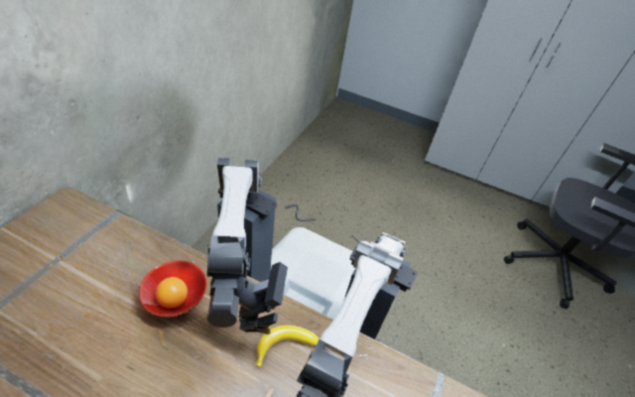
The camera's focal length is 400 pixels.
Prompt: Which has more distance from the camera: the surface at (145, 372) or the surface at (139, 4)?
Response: The surface at (139, 4)

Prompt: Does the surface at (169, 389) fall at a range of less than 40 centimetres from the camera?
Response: No

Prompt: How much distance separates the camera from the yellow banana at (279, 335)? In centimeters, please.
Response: 97.9 centimetres

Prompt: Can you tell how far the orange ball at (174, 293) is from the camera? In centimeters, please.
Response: 97.9 centimetres

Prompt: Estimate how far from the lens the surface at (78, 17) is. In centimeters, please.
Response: 110.7 centimetres

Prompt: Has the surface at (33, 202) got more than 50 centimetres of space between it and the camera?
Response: Yes

